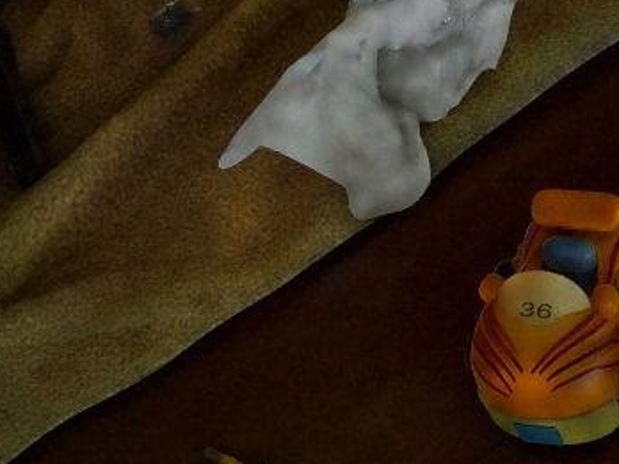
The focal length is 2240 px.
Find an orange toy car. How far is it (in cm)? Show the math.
Location: (557, 278)
Edges: (530, 442), (616, 195)
Size in pixels = sqrt((616 - 530)^2 + (442 - 195)^2) = 262 px
Actual size ≈ 13.0 cm
Distance = focal length * actual size / size in pixels = 2240 * 13.0 / 262 = 111.1 cm
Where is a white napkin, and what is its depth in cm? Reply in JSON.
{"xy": [418, 43], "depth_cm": 124.8}
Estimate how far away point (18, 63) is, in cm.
136.7
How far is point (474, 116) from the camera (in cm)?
124.1
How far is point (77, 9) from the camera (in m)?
1.37
